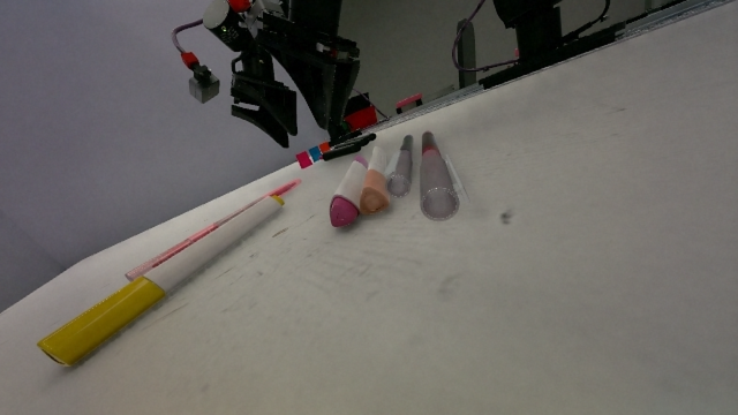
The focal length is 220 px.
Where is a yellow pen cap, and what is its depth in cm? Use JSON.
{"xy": [127, 306], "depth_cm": 8.8}
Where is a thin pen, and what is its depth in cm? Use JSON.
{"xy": [223, 239], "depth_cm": 12.7}
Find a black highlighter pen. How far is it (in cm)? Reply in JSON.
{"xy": [354, 149], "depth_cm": 33.7}
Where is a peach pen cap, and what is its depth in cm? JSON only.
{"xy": [378, 198], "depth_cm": 9.0}
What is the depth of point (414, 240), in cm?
6.5
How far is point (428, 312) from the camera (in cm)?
4.1
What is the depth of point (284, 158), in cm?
99.6
